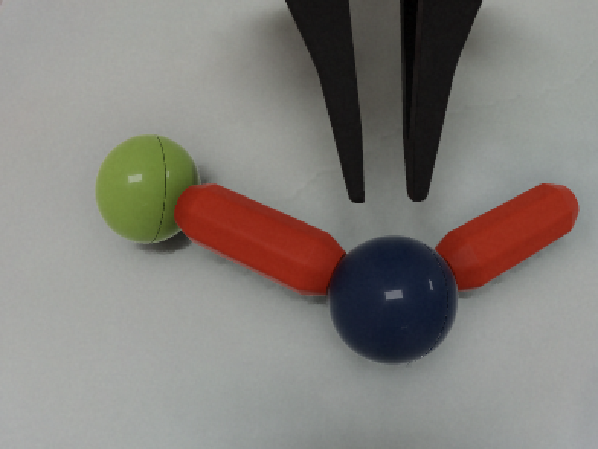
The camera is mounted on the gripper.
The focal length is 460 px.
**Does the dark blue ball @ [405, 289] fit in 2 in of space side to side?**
yep

